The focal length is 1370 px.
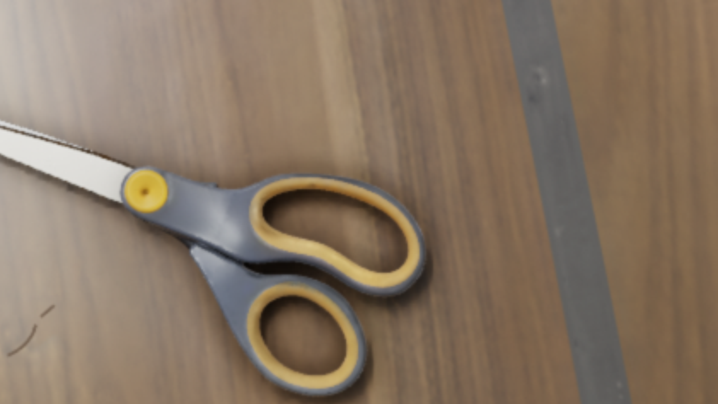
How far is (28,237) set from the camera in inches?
20.49

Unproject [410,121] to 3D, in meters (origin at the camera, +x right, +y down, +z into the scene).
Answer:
(0.020, -0.031, 0.540)

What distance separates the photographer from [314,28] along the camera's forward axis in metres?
0.541

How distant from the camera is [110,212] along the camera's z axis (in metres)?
0.525

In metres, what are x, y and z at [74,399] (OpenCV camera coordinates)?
(-0.108, 0.075, 0.515)

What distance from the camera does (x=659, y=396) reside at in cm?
53.6

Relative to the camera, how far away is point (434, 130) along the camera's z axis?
1.773ft

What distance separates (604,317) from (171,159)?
7.04 inches

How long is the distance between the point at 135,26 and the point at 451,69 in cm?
12.5

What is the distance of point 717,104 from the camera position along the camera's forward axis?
552 mm

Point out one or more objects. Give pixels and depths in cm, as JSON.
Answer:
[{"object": "grey scissors", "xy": [232, 225], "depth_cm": 51.3}]

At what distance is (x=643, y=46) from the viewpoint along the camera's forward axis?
1.812 feet

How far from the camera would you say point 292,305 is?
527mm

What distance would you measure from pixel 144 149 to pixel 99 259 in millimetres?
46

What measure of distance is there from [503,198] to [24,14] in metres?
0.201
